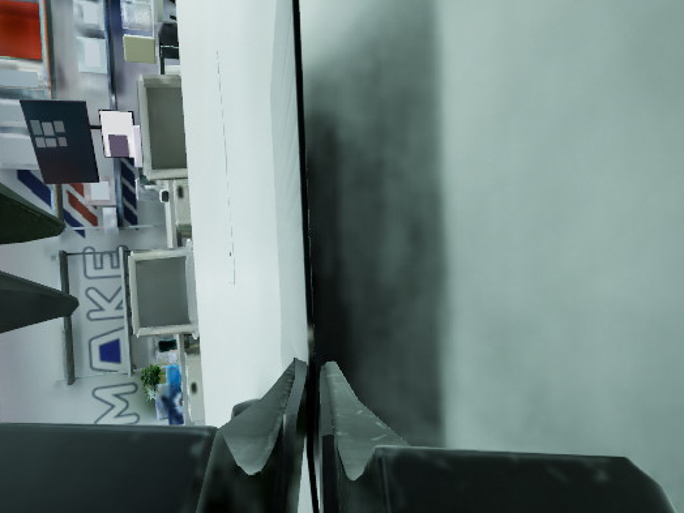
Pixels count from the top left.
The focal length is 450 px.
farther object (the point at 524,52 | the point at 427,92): point at 427,92
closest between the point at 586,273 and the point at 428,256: point at 586,273
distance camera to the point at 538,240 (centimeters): 11
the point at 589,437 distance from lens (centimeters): 10
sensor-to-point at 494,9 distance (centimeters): 12
